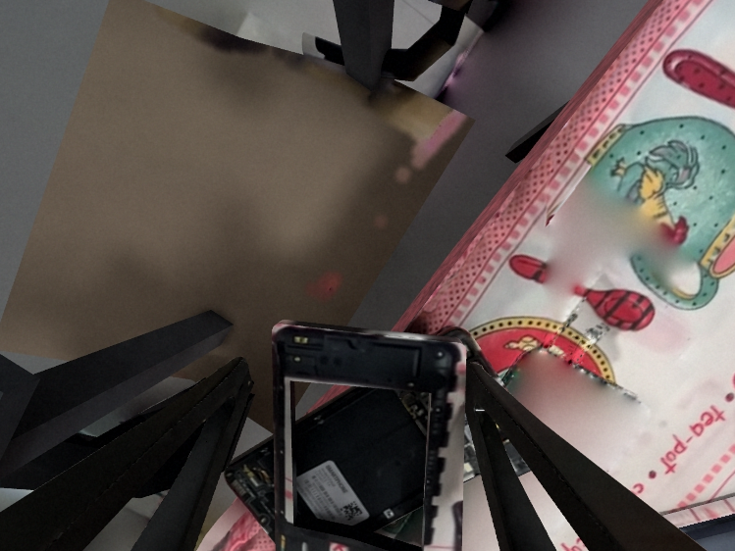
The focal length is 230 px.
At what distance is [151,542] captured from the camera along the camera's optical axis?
63mm

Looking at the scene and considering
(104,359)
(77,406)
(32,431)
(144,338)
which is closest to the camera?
(32,431)

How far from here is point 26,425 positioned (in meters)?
0.16

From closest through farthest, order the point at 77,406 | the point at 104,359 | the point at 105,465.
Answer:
the point at 105,465 → the point at 77,406 → the point at 104,359

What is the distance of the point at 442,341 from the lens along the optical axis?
0.284ft

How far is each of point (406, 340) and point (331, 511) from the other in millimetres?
109

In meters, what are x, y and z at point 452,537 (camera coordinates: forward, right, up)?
(0.099, 0.039, -0.121)

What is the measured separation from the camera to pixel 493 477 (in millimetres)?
73

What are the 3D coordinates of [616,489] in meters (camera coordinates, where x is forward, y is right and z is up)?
(0.046, 0.052, -0.046)

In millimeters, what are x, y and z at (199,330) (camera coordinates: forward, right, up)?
(326, -239, -84)

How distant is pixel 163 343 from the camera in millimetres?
276

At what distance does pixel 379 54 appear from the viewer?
0.924 feet

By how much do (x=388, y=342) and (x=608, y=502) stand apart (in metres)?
0.06

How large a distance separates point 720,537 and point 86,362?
1.482ft

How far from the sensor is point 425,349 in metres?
0.09

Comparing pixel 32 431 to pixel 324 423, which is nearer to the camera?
pixel 324 423

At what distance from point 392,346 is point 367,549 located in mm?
106

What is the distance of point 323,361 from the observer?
3.76 inches

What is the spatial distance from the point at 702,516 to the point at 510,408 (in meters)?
0.15

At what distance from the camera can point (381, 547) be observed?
10.4cm

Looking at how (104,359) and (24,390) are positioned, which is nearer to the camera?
(24,390)

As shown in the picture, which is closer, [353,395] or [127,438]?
[127,438]

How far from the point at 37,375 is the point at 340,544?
0.27 metres
